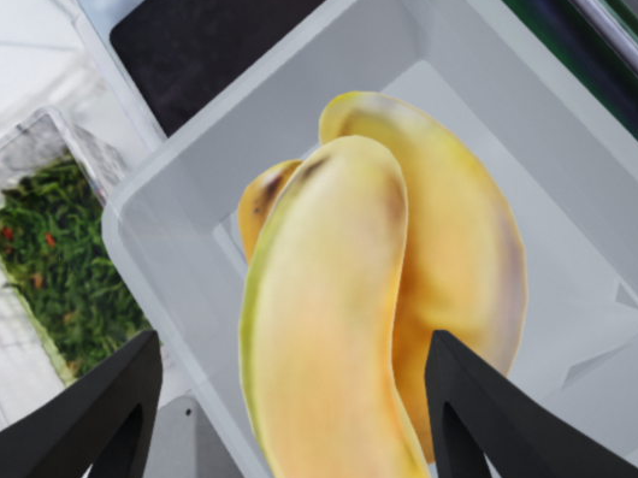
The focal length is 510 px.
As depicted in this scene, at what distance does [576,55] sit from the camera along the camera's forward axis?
198 mm

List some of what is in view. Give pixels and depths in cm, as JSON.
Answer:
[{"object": "yellow curved fruit", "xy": [326, 373], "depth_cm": 14.2}]

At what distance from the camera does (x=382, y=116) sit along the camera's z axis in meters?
0.190

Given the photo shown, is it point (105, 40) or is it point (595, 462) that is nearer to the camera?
point (595, 462)

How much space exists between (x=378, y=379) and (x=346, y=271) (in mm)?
33

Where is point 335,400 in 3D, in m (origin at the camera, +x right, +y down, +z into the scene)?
(0.005, 0.045, 0.143)

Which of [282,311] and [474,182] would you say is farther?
[474,182]

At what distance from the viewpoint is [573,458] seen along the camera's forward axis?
65 mm

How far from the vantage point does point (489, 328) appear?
0.585 ft

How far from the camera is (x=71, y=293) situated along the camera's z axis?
1193 mm

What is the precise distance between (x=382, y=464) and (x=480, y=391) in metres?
0.080

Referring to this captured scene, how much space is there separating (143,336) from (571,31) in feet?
0.630

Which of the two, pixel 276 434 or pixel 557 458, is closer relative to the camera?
pixel 557 458

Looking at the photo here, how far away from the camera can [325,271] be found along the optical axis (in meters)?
0.142

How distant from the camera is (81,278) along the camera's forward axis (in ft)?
3.902

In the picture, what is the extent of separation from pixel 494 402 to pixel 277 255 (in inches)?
3.08

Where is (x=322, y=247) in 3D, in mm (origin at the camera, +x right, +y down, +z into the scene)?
(1, 2, 142)

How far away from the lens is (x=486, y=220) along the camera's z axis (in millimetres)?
180
